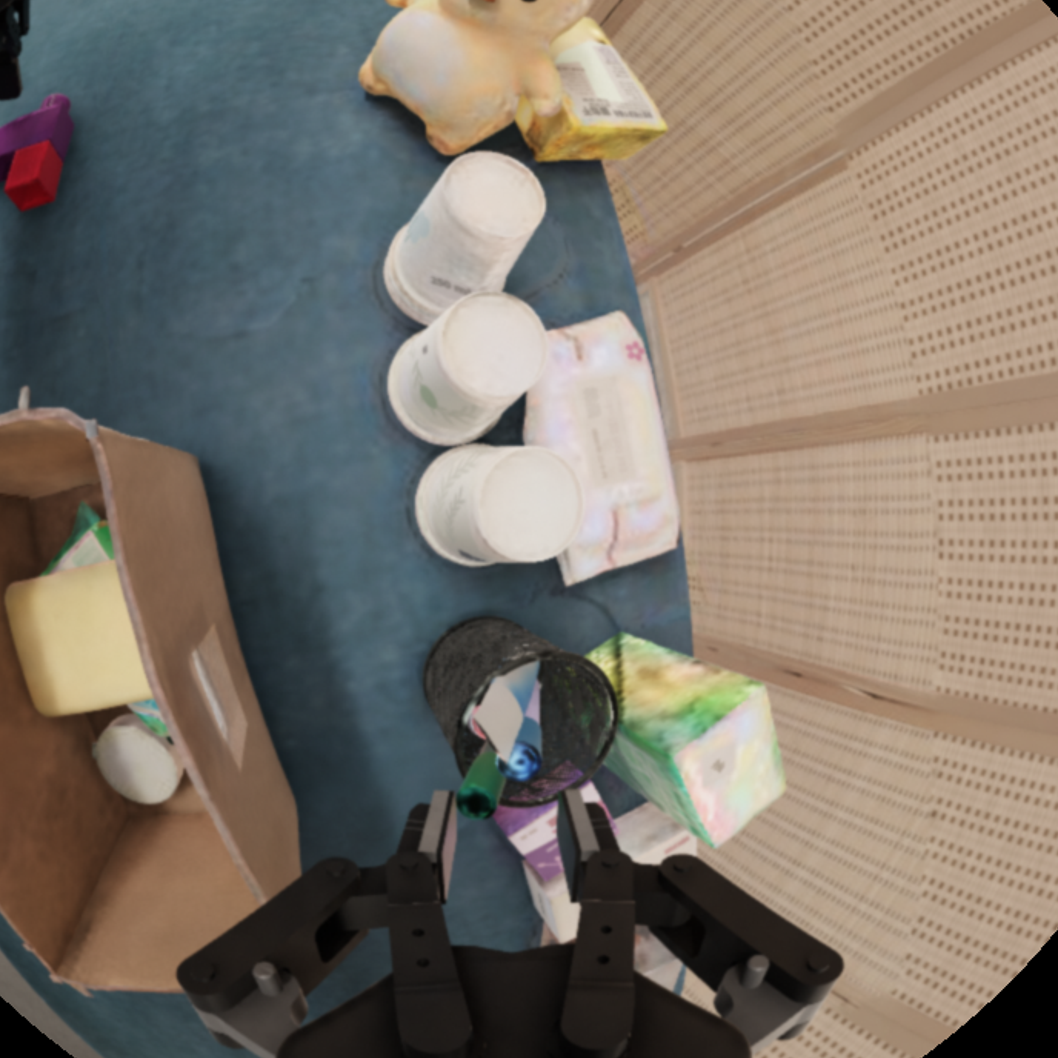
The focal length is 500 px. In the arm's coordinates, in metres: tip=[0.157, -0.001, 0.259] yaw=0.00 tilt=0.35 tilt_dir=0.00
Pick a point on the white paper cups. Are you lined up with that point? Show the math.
White paper cups: at (488, 209)
Going straight down, the gripper lands at: (413, 673)
Gap right in the image: about 0.017 m
Gap up in the image: about 0.247 m
Image right, in the arm's axes = (cos(yaw), sin(yaw)) = (cos(0.00), sin(0.00)) = (1.000, 0.000)
Image up, in the arm's axes = (-sin(yaw), cos(yaw)) = (0.000, 1.000)
Move = gap right * image right + gap up * image up = 0.017 * (1.000, 0.000) + 0.247 * (0.000, 1.000) = (0.017, 0.247) m
New position = tip + move = (0.157, -0.001) + (0.017, 0.247) = (0.174, 0.246) m
Length of the move = sqrt(0.017^2 + 0.247^2) = 0.248 m
Lined up (within 0.02 m)? 0.248 >= 0.02, so no
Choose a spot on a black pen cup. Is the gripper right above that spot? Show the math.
Black pen cup: at (488, 649)
Going straight down, the gripper lands at: (413, 673)
Gap right in the image: about 0.028 m
Gap up in the image: about 0.032 m
Image right, in the arm's axes = (cos(yaw), sin(yaw)) = (cos(0.00), sin(0.00)) = (1.000, 0.000)
Image up, in the arm's axes = (-sin(yaw), cos(yaw)) = (0.000, 1.000)
Move = gap right * image right + gap up * image up = 0.028 * (1.000, 0.000) + 0.032 * (0.000, 1.000) = (0.028, 0.032) m
New position = tip + move = (0.157, -0.001) + (0.028, 0.032) = (0.185, 0.031) m
Length of the move = sqrt(0.028^2 + 0.032^2) = 0.043 m
Lined up (within 0.02 m)? 0.043 >= 0.02, so no
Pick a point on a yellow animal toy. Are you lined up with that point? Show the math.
Yellow animal toy: at (495, 2)
Going straight down, the gripper lands at: (413, 673)
Gap right in the image: about 0.015 m
Gap up in the image: about 0.415 m
Image right, in the arm's axes = (cos(yaw), sin(yaw)) = (cos(0.00), sin(0.00)) = (1.000, 0.000)
Image up, in the arm's axes = (-sin(yaw), cos(yaw)) = (0.000, 1.000)
Move = gap right * image right + gap up * image up = 0.015 * (1.000, 0.000) + 0.415 * (0.000, 1.000) = (0.015, 0.415) m
New position = tip + move = (0.157, -0.001) + (0.015, 0.415) = (0.172, 0.414) m
Length of the move = sqrt(0.015^2 + 0.415^2) = 0.415 m
Lined up (within 0.02 m)? 0.415 >= 0.02, so no
